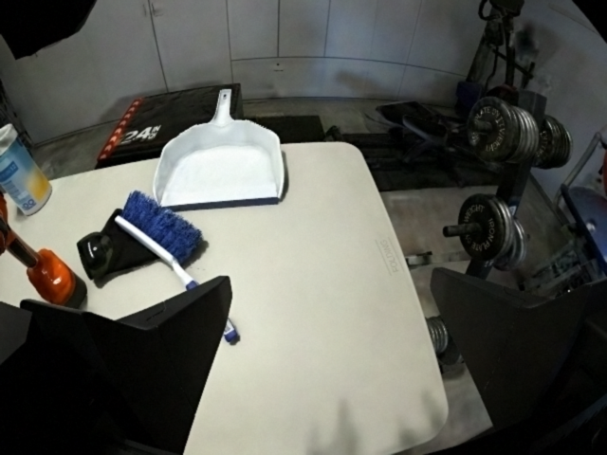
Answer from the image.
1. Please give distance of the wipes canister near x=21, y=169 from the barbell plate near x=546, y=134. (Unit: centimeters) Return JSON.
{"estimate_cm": 116.8}
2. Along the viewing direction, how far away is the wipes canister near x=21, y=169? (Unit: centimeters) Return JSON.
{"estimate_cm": 36.0}
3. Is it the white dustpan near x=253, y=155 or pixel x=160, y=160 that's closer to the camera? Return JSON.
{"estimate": "pixel x=160, y=160"}
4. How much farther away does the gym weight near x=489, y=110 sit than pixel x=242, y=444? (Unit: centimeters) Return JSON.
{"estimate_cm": 14.6}
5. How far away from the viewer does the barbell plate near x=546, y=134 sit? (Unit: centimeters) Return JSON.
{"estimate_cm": 40.3}
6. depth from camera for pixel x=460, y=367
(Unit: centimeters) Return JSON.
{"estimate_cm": 108.4}
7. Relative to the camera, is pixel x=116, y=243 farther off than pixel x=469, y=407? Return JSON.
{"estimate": false}
